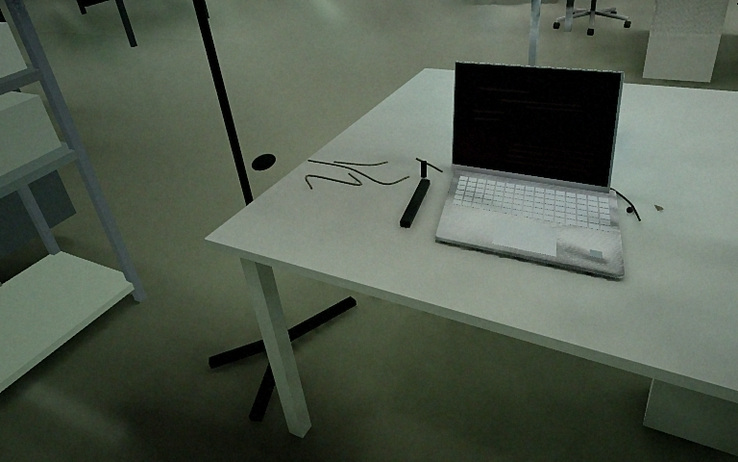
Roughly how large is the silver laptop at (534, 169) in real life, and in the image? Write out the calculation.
Physical size: about 37.3 cm
Edge pixels: (451, 164), (612, 174)
Size in pixels = sqrt((612 - 451)^2 + (174 - 164)^2) = 161 px
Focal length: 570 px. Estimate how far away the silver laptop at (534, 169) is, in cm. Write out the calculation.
Distance from the camera = focal length * physical size / size in pixels = 570 * 37.3 / 161 = 132.1 cm
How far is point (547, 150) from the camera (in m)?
1.306
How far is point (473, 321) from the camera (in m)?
1.016
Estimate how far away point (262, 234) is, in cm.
130.0
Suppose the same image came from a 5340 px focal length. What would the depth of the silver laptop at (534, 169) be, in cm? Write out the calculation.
Distance from the camera = focal length * physical size / size in pixels = 5340 * 37.3 / 161 = 1237.2 cm
